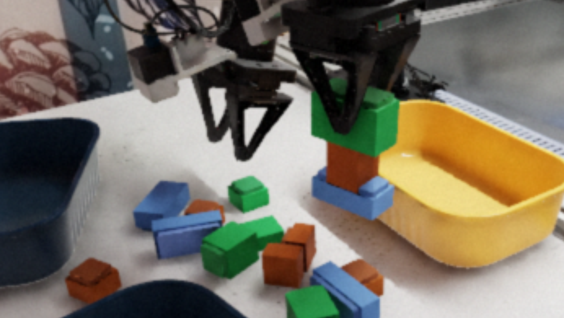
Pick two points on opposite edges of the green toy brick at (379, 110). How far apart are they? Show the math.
Physical size: about 3.6 cm
Edge pixels: (371, 133), (387, 91)
Apparent size = sqrt((387 - 371)^2 + (133 - 91)^2) = 45 px
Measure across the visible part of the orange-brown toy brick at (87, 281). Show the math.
Physical size: about 4.4 cm
Edge pixels: (68, 291), (115, 268)
Apparent size = sqrt((115 - 68)^2 + (291 - 268)^2) = 52 px
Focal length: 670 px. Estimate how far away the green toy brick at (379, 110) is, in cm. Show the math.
Distance = focal length * physical size / apparent size = 670 * 3.6 / 45 = 53.6 cm
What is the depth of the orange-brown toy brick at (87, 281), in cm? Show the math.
Distance = focal length * physical size / apparent size = 670 * 4.4 / 52 = 56.7 cm
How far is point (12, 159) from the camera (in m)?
0.77
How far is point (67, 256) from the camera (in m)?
0.61
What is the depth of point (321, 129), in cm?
54.4
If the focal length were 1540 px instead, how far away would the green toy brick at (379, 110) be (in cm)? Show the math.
Distance = focal length * physical size / apparent size = 1540 * 3.6 / 45 = 123.2 cm
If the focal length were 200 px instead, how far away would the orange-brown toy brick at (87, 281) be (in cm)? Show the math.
Distance = focal length * physical size / apparent size = 200 * 4.4 / 52 = 16.9 cm
